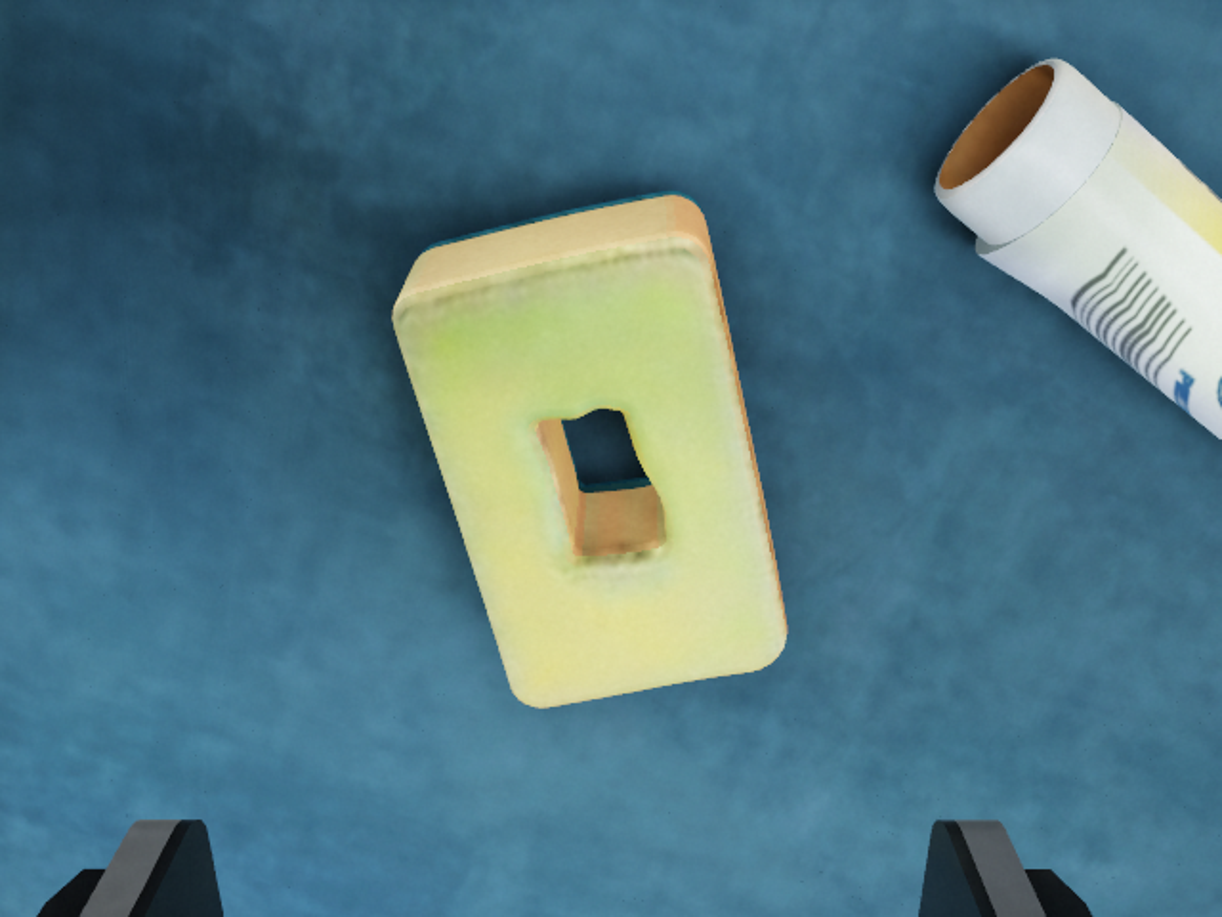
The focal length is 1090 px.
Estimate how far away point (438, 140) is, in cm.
25.1
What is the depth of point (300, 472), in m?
0.285
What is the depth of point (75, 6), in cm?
24.0
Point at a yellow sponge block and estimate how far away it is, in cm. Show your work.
Position in the image: (610, 572)
Edge pixels: (538, 217), (637, 691)
Size in the image = √((637 - 538)² + (691 - 217)²) = 484 px
Physical size ≈ 11.7 cm
Depth = focal length · physical size / size in the image = 1090 · 11.7 / 484 = 26.3 cm
